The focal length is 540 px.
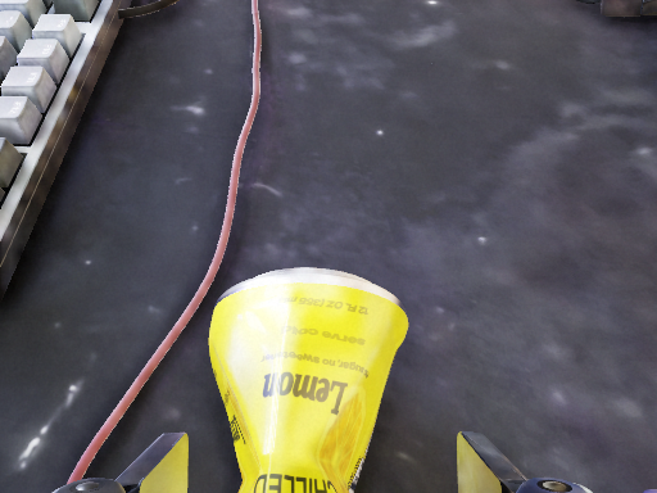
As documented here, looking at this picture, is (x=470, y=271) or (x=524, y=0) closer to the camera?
(x=470, y=271)

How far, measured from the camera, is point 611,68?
13.57 inches

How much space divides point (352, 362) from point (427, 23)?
0.898 ft

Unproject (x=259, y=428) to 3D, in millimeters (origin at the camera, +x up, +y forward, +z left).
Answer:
(-44, 132, 17)

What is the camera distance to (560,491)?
9.4cm

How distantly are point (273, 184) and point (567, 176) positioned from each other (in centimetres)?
15.8

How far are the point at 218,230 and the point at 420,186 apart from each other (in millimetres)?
103

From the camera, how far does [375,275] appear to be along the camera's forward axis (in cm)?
24.3

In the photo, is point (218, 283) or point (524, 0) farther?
point (524, 0)

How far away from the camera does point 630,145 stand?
1.008 feet

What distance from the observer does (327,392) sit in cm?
14.1

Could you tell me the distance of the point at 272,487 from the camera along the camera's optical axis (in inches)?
4.80

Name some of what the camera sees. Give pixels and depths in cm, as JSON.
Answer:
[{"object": "yellow crushed can", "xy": [306, 426], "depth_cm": 13.2}, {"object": "mouse cable", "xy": [78, 475], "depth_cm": 18.2}, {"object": "keyboard cable", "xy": [121, 13], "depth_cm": 29.8}]

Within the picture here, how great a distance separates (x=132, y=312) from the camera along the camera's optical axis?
22.1 cm

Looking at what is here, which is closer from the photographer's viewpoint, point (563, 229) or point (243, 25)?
point (563, 229)

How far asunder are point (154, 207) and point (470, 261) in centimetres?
14.9

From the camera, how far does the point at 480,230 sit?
0.264 metres

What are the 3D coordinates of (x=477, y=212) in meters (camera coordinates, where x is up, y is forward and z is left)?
(0.017, 0.270, -0.075)
